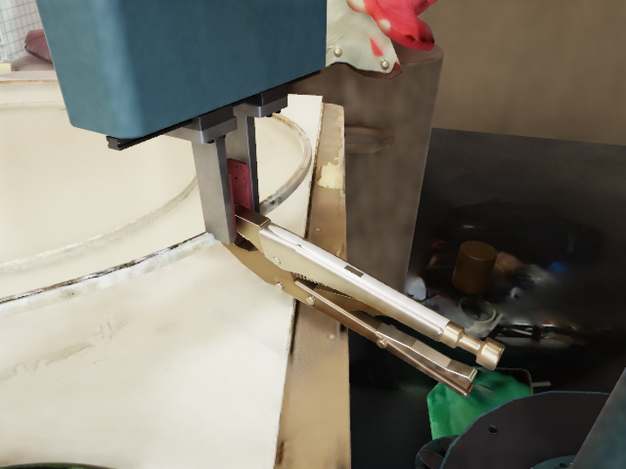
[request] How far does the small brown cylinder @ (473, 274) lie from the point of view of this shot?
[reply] approximately 1.254m
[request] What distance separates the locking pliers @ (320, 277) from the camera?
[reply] approximately 0.279m
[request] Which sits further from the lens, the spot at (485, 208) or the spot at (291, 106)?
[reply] the spot at (485, 208)
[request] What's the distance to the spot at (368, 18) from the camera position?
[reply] approximately 0.724m
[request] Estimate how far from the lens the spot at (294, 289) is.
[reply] approximately 0.302m
